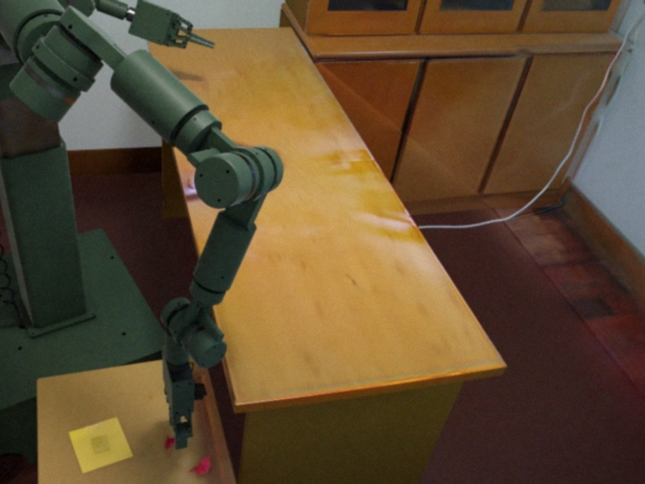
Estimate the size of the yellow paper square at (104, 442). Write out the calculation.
Actual size ~ 10.0 cm
Edges: (75, 452), (125, 436)
Size in the image = sqrt((125 - 75)**2 + (452 - 436)**2) = 52 px
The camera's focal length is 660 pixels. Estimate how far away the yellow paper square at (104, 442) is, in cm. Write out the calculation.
Depth = focal length * actual size / size in the image = 660 * 10.0 / 52 = 126.9 cm
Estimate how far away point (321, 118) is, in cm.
183.2
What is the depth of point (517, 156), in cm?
266.5
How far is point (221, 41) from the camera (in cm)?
216.5
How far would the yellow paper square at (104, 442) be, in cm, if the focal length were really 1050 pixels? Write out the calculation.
Depth = focal length * actual size / size in the image = 1050 * 10.0 / 52 = 201.9 cm
